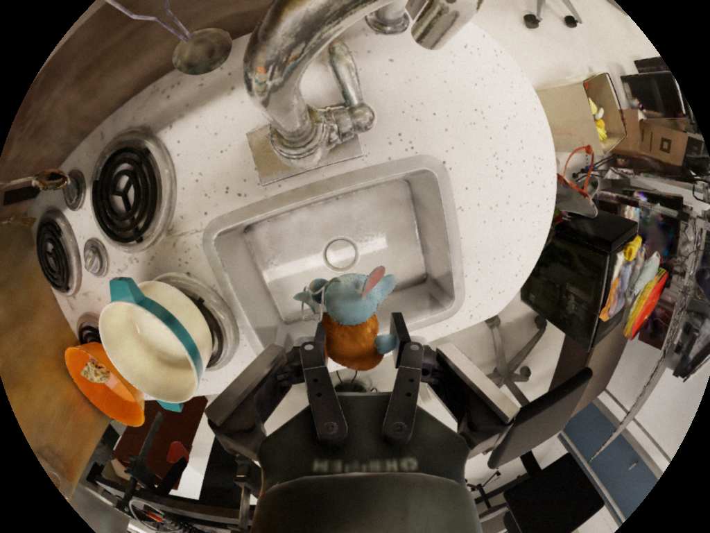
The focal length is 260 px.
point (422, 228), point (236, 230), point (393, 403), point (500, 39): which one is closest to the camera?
point (393, 403)

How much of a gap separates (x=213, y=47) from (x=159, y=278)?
0.229 meters

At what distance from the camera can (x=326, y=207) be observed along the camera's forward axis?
0.293m

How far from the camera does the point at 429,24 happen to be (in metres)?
0.071

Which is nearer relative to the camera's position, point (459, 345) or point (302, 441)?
point (302, 441)

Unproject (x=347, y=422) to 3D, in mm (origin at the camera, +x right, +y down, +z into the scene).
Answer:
(-3, 64, 91)

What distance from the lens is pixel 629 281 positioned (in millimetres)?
456

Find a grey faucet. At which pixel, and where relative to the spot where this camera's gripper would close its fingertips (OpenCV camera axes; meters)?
(281, 103), offset (-0.027, -0.092, -0.115)

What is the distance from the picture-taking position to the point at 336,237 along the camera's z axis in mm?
306

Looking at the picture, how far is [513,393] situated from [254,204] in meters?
1.236

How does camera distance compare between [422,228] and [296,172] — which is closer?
[296,172]

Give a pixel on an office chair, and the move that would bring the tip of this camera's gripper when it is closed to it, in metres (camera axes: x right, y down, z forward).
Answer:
(565, 395), offset (0.753, 0.424, 0.434)

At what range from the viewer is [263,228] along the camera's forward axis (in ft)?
0.957

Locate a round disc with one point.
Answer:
[194, 52]

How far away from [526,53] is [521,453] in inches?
67.48

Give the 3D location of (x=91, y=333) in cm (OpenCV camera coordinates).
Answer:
(-38.7, 9.8, 22.4)

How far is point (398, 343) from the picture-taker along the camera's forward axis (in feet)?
0.476

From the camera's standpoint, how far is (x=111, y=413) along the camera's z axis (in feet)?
0.768

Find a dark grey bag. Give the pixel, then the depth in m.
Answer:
[570,196], 0.563 m

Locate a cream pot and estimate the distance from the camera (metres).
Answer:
(148, 355), 0.227 metres

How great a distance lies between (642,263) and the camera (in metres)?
0.403

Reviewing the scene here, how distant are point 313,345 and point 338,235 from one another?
0.190 metres
